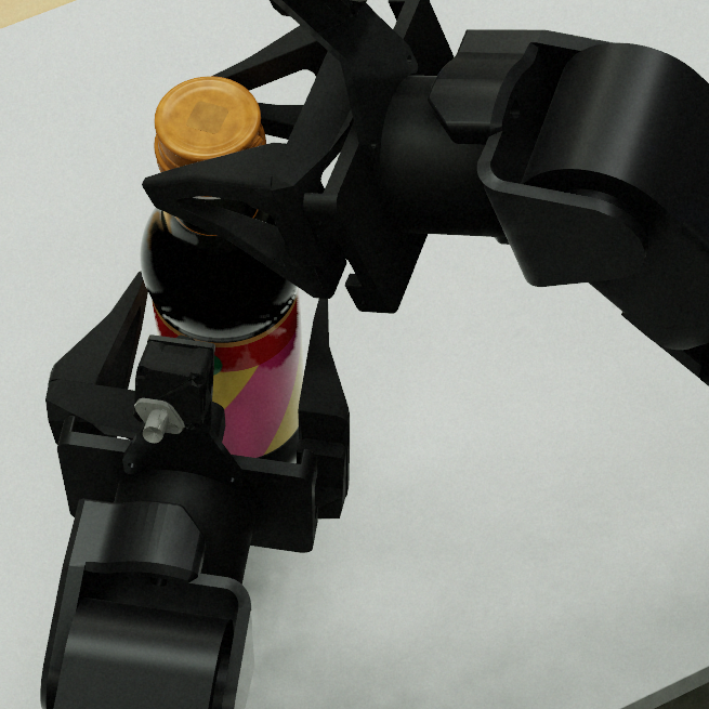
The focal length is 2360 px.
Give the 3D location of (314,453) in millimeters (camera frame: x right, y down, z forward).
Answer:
(-16, 40, 945)

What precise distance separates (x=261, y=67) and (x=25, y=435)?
0.32m

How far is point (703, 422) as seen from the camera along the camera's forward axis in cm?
114.1

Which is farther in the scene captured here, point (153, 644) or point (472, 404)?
point (472, 404)

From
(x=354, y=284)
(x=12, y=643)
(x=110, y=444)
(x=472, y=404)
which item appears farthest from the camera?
(x=472, y=404)

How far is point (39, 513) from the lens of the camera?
3.644 feet

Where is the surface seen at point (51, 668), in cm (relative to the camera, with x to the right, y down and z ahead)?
(-11.4, 11.9, 88.9)

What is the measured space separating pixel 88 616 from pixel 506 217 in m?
0.23

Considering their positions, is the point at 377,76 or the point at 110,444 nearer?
the point at 377,76

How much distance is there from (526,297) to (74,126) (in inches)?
10.08

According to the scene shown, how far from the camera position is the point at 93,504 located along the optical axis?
914 mm

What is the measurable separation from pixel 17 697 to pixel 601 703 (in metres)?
0.26

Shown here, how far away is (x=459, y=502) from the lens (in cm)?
111.6

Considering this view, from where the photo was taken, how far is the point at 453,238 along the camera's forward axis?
119.7cm

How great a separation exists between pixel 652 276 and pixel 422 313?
36.3 cm

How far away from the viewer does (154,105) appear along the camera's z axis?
1241mm

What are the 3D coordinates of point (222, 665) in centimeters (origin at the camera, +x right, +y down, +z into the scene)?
(-5.0, 11.8, 89.1)

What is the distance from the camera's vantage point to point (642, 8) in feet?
4.20

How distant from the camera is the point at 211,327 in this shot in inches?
36.86

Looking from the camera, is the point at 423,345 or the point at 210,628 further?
the point at 423,345

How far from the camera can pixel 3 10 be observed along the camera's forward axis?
4.273 ft

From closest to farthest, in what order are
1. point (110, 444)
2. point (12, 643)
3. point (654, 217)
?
point (654, 217) → point (110, 444) → point (12, 643)

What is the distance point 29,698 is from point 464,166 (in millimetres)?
379
